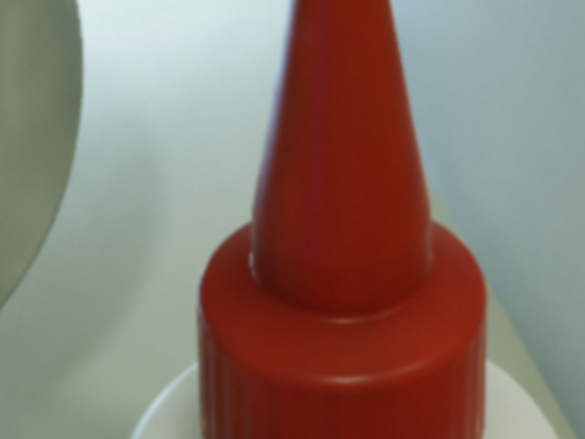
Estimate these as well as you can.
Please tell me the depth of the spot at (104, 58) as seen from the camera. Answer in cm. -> About 50.3 cm.
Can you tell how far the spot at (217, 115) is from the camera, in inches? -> Estimated at 18.5 in.
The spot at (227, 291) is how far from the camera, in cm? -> The spot at (227, 291) sits about 10.8 cm away.
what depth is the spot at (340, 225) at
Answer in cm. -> The spot at (340, 225) sits about 9.9 cm away.
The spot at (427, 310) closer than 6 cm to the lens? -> no
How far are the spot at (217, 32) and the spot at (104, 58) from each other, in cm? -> Around 4.3 cm, point to point.
